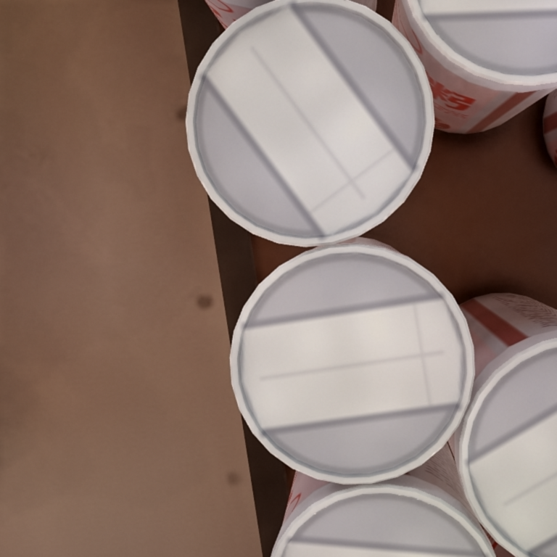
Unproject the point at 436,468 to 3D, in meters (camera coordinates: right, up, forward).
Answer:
(0.050, -0.060, 0.232)

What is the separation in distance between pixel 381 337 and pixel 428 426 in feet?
0.089

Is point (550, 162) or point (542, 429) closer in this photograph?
point (542, 429)

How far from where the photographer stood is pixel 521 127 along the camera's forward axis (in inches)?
11.96

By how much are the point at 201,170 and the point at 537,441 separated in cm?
11.5

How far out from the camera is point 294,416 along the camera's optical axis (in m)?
0.202

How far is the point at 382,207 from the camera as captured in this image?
195 mm

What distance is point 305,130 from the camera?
0.641ft

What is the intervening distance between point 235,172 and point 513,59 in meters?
0.077

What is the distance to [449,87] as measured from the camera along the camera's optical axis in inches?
8.73

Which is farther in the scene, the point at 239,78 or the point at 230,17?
the point at 230,17

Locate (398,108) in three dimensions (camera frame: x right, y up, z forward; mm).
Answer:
(31, 44, 192)

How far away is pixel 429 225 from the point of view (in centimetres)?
31.1

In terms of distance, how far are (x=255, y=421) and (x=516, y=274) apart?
156mm

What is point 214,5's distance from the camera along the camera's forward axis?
0.226 metres

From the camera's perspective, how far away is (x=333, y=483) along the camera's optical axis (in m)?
0.209
